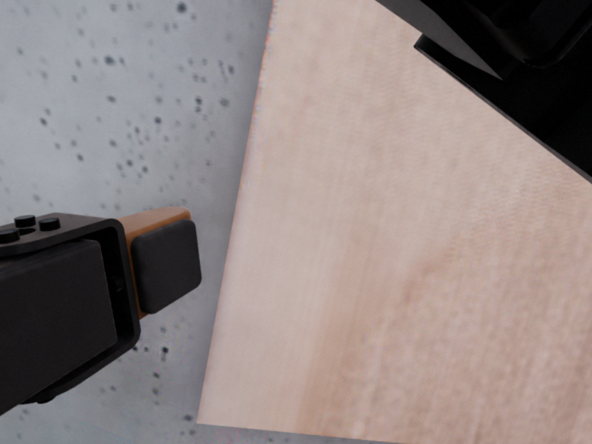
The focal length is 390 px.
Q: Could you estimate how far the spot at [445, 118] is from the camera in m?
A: 0.113 metres
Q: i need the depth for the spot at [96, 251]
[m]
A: 0.098 metres
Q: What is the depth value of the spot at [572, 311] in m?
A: 0.128 metres
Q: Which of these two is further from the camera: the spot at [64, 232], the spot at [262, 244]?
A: the spot at [262, 244]
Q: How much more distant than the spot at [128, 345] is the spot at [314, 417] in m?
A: 0.026 metres
